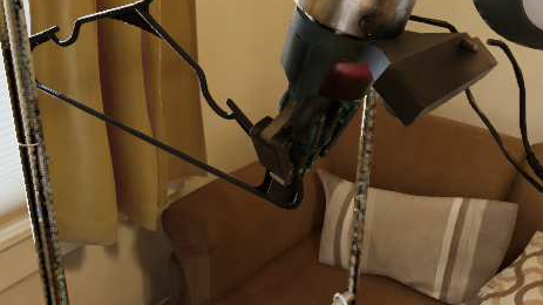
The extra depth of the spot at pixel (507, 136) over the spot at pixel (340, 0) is 1.8 m.
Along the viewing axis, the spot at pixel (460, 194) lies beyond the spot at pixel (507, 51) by 1.7 m.
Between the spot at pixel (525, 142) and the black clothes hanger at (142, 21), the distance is 0.4 m.
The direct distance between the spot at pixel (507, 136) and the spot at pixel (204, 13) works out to 1.1 m.
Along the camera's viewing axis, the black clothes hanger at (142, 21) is 0.6 m out.
